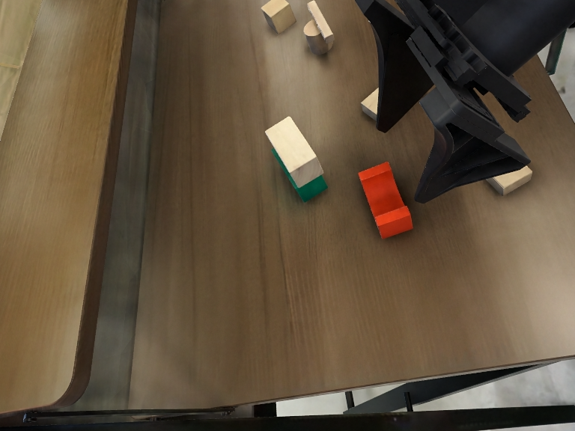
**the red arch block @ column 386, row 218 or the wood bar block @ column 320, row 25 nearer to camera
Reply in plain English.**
Of the red arch block @ column 386, row 218 and the wood bar block @ column 320, row 25, the one in front from the camera's view is the red arch block.

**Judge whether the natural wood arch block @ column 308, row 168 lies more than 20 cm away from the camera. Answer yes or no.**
yes

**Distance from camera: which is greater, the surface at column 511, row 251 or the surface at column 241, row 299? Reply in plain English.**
Seen from the camera, of the surface at column 511, row 251 and the surface at column 241, row 299 the further one is the surface at column 241, row 299.

